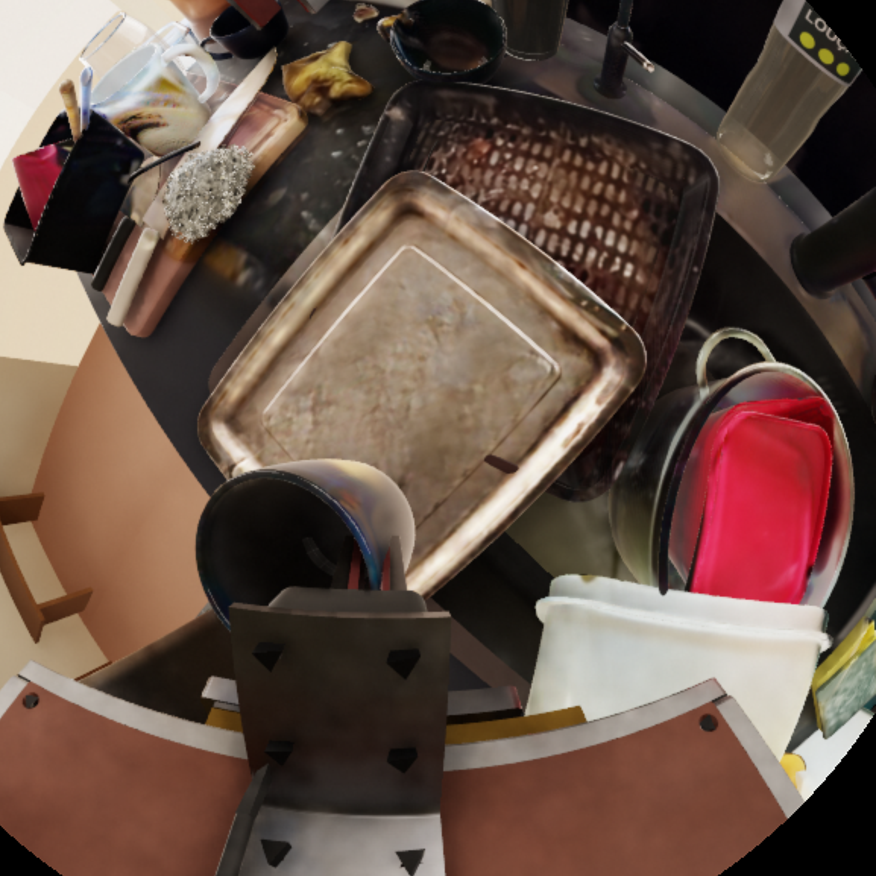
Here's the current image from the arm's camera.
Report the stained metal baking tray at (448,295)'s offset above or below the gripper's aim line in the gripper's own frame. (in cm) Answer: up: 9.8
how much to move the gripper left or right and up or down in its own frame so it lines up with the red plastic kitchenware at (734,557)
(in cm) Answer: right: 23.3, down: 5.3
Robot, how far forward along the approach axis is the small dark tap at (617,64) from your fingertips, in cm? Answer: 11.8
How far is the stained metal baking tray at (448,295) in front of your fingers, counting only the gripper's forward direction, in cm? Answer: 13.5
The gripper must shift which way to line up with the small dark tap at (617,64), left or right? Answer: right
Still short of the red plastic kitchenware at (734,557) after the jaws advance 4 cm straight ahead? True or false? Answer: False.
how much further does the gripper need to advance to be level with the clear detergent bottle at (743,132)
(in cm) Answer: 7.5
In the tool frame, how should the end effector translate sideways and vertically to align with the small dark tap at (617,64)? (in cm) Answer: right: 17.6, up: 29.0
